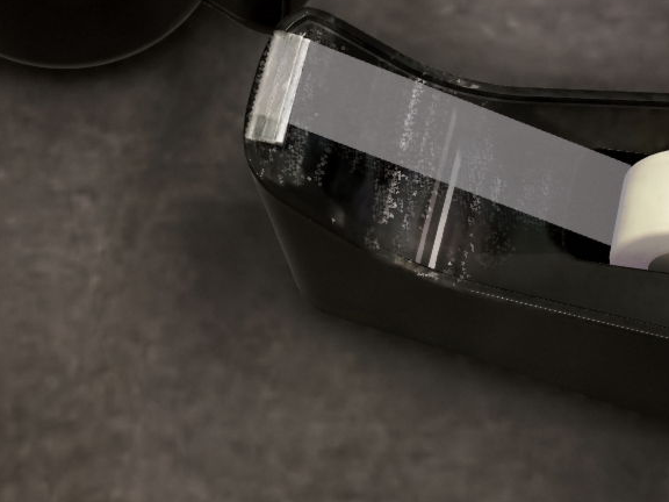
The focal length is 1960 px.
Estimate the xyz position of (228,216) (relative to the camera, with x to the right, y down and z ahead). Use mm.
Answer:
(-24, -8, 447)

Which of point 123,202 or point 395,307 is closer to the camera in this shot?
point 395,307

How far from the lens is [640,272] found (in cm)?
39.7

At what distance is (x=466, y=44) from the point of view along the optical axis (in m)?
0.468

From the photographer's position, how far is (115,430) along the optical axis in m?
0.424

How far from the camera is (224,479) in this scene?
0.427 m

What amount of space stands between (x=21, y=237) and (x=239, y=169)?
52mm

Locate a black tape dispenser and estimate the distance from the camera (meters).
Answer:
[488, 230], 0.405 meters

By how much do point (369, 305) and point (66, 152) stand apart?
0.083 m

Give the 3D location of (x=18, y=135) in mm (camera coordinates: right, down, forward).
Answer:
(-74, -27, 457)

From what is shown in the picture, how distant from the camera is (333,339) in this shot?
440mm

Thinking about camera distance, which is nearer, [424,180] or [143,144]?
[424,180]

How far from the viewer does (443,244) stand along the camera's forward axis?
15.91 inches

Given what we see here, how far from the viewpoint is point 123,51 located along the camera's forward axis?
0.449m

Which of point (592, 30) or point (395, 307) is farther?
point (592, 30)

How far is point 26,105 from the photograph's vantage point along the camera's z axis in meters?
0.460

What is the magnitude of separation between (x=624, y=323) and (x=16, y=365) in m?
0.136

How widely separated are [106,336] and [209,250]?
0.030m
